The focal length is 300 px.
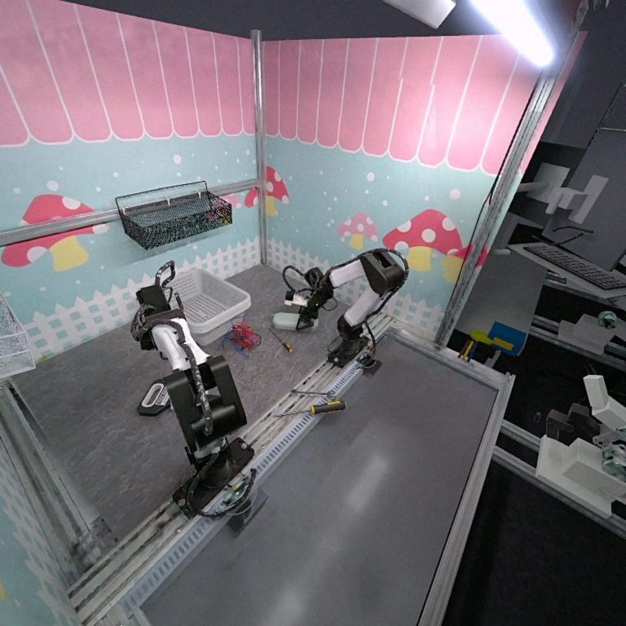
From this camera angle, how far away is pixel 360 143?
108.3cm

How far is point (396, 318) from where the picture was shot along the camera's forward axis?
1331 millimetres

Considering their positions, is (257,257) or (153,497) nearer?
(153,497)

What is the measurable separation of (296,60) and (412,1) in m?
0.960

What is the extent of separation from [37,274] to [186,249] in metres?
0.510

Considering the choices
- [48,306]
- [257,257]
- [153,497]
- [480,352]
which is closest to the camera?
[153,497]

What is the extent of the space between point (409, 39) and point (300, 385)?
1099mm

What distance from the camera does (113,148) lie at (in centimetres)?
96.5

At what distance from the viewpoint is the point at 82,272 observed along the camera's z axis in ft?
3.399

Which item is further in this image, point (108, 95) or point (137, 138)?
point (137, 138)

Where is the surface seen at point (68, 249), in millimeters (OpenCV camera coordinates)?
(-800, -207, 978)

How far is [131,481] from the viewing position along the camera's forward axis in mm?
727

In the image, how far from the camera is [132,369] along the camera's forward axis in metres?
1.005

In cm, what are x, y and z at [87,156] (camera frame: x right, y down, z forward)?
(-69.6, -48.2, 92.2)

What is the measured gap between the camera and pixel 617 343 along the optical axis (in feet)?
5.788

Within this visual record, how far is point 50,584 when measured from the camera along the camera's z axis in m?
0.520

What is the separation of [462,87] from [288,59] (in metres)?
0.663

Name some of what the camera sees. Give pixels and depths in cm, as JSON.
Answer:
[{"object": "white plastic basket", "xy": [197, 272], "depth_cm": 130.6}, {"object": "keyboard", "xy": [579, 268], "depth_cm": 94.9}, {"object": "pale green case", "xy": [286, 323], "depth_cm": 119.8}, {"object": "black wire basket", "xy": [129, 227], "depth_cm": 101.1}]
